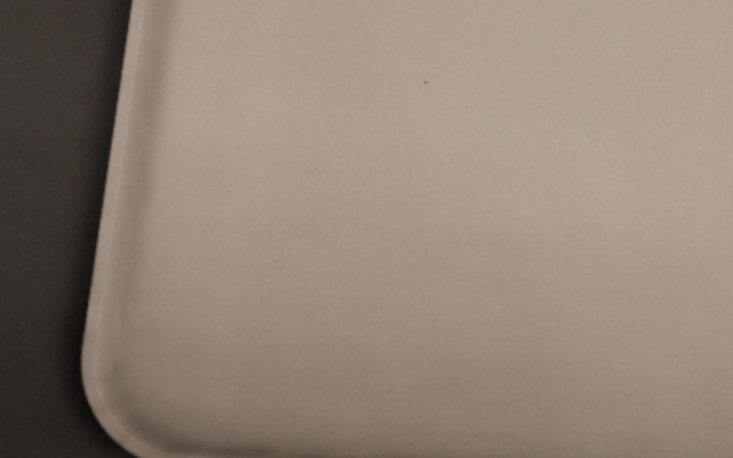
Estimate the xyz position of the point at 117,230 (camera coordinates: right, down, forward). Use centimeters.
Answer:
(-8.0, 0.1, 38.5)

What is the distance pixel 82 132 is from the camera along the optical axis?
15.88 inches

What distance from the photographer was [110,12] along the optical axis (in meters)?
0.413

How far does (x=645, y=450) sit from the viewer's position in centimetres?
38.2

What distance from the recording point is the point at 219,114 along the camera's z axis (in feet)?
1.324

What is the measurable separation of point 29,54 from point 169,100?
5.0 centimetres

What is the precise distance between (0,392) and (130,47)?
0.119m

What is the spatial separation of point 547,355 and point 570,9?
0.123m

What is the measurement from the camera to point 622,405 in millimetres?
385

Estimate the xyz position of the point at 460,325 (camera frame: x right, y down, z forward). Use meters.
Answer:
(0.031, 0.032, 0.390)

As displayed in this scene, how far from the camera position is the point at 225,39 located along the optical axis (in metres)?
0.409

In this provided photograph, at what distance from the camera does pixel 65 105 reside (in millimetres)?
405

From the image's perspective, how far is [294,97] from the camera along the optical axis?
15.97 inches

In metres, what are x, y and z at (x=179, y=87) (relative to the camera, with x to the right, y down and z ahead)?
(-0.063, -0.048, 0.405)

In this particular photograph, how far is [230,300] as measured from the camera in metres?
0.389

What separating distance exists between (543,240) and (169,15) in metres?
0.149

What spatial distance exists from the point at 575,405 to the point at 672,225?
7.1cm

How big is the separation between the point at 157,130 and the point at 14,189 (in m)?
0.050
